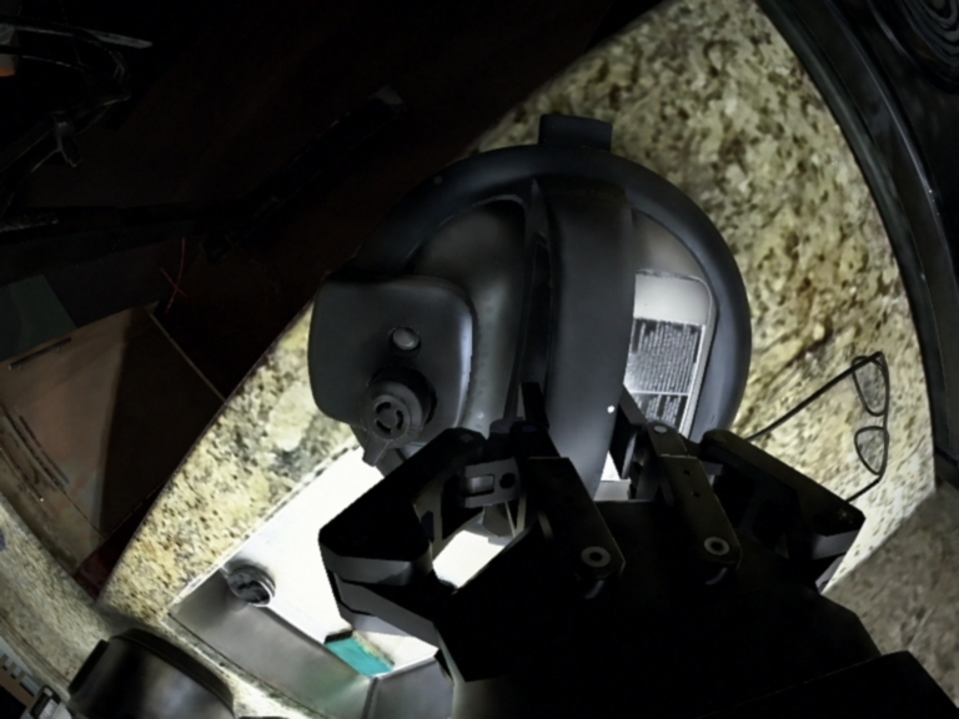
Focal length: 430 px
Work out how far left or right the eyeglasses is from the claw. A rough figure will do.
31 cm to the right

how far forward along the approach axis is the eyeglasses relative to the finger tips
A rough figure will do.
Approximately 8 cm

